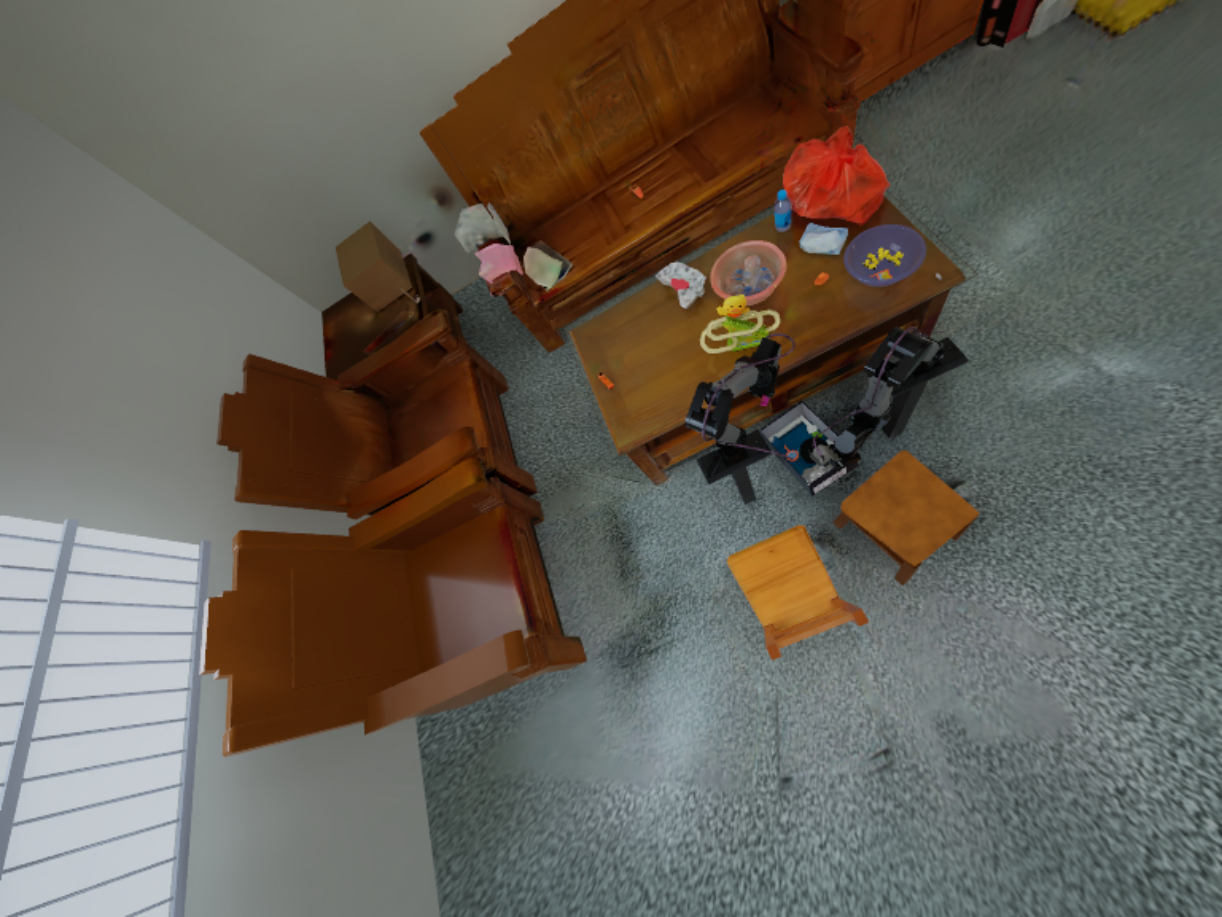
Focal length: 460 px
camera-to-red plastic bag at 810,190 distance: 1.61 metres
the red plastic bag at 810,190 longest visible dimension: 0.36 metres
